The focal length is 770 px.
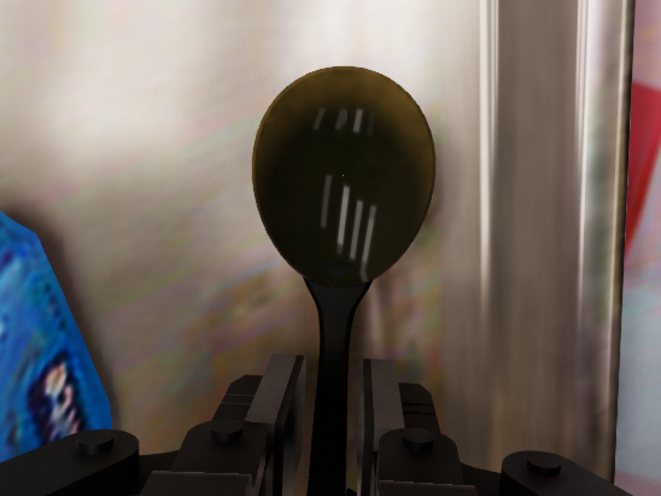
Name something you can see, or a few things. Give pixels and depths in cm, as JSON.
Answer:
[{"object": "dark spoon", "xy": [328, 210], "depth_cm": 15.3}]

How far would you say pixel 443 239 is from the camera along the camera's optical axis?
0.523 ft

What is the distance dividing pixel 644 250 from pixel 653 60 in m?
0.039

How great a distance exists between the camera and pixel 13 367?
151mm

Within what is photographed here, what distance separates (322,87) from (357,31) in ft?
0.060

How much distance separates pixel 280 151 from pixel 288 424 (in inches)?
1.99

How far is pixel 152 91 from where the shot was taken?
0.156 m

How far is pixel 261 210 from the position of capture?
0.147m

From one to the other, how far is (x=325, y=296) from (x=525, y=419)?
1.98 inches

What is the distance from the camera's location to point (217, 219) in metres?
0.161

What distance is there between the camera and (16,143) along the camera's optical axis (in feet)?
0.523

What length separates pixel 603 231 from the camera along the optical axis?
0.140 meters

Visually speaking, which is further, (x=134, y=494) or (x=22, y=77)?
(x=22, y=77)

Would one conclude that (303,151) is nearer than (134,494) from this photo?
No

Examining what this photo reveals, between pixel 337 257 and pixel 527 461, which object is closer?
pixel 527 461

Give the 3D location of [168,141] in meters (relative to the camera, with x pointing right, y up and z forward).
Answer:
(-0.033, 0.021, 0.158)

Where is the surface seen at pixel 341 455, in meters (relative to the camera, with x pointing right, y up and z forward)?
(0.002, -0.043, 0.157)

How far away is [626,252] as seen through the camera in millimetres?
159
